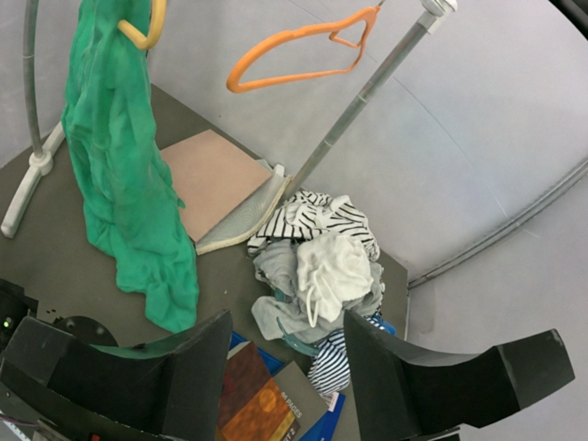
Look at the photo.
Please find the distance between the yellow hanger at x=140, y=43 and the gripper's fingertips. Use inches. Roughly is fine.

8 inches

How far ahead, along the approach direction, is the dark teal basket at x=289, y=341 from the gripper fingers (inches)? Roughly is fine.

4 inches

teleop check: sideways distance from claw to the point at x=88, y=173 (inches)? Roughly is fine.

left: 14 inches

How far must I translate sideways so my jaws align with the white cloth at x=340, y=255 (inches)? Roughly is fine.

right: 3 inches

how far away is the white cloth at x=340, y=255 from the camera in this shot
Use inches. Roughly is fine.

16 inches

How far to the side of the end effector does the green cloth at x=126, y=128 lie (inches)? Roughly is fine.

left: 8 inches

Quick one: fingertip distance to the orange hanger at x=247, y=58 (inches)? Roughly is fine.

7 inches

